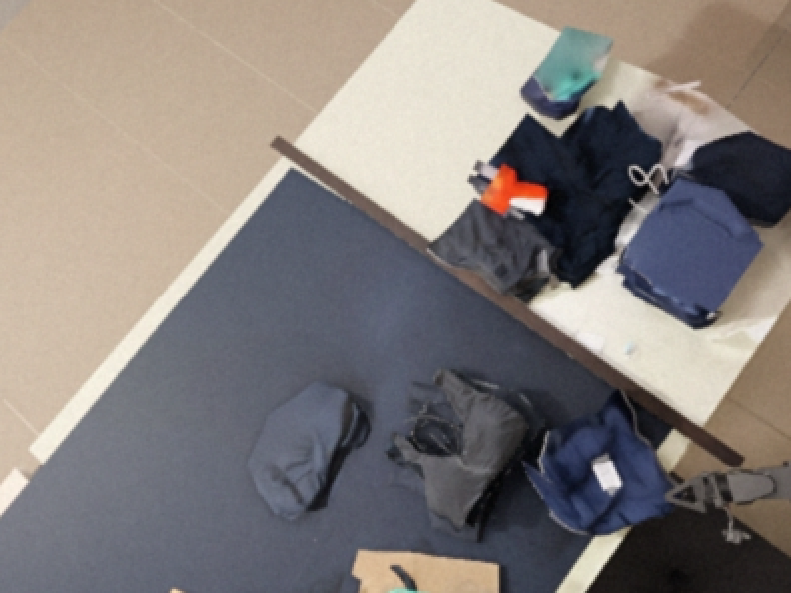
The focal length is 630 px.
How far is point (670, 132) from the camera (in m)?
1.59
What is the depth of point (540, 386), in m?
1.47
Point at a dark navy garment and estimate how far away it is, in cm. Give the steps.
Pixel: (584, 156)
Opposite edges: (529, 222), (637, 120)
Size in pixels = sqrt((637 - 529)^2 + (222 - 120)^2) = 149 px
True size: about 36.4 cm
Depth = focal length * true size / size in pixels = 630 * 36.4 / 149 = 153.9 cm
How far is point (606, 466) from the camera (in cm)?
133.5
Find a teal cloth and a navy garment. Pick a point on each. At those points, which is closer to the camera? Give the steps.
Teal cloth: pixel (568, 72), depth: about 158.1 cm
Navy garment: pixel (600, 496), depth: about 132.0 cm
Comparison: 132.0 < 158.1
Closer: navy garment
